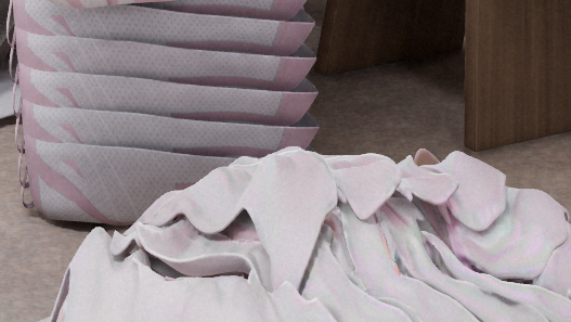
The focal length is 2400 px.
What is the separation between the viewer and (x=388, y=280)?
1615mm

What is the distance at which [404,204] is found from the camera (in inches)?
66.17

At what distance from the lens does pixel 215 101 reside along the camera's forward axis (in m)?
1.963

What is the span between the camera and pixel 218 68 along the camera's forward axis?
1958mm

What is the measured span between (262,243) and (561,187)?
55.9 cm

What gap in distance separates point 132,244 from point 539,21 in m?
0.621

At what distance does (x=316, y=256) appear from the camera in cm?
161.7

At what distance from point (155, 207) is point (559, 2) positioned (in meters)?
0.637

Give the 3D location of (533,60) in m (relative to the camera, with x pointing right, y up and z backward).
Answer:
(0.230, 0.093, -2.221)

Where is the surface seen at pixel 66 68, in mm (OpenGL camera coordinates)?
(-176, 74, -1932)

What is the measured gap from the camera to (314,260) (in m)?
1.615

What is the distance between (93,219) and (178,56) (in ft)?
0.505

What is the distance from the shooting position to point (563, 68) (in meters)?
2.246

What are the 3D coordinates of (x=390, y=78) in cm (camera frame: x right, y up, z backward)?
(10.4, 8.2, -238.0)

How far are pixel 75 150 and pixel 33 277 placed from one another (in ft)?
0.400

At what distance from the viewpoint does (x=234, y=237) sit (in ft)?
5.522

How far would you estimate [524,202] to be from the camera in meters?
1.726
